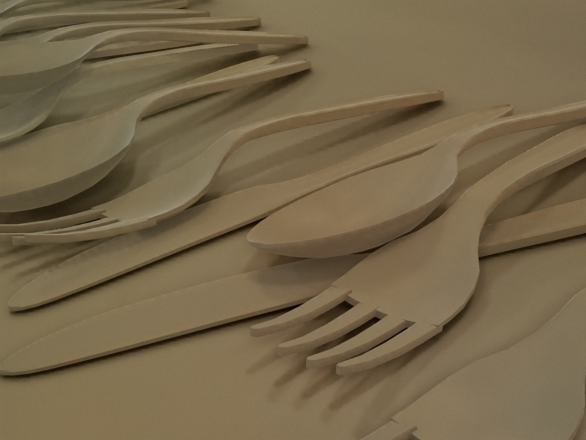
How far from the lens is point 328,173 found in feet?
0.81

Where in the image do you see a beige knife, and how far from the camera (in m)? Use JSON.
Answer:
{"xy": [256, 295], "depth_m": 0.193}

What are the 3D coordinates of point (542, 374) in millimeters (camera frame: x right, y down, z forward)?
(40, 25, 156)

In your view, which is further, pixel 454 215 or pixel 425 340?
pixel 454 215

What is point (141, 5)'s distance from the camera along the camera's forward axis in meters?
0.42

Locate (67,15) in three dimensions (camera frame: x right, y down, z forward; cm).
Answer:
(-8.5, -7.7, 36.7)

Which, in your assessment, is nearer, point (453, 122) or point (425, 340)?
point (425, 340)

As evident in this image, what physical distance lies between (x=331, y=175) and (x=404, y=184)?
24 mm

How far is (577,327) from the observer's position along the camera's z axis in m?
0.16

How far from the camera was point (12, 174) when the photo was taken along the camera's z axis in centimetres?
24.8

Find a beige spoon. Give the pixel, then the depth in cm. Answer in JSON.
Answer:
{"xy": [390, 199], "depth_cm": 22.6}

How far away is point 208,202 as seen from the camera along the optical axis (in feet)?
0.77

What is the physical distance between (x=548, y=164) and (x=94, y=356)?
4.44 inches

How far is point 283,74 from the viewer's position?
31.5cm

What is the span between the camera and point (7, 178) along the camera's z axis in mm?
246

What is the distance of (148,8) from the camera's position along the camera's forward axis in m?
0.41

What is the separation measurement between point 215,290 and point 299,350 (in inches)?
1.33

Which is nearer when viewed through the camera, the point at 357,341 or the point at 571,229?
the point at 357,341

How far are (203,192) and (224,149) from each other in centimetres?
1.8

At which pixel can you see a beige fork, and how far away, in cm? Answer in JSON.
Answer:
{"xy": [146, 208], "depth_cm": 23.1}
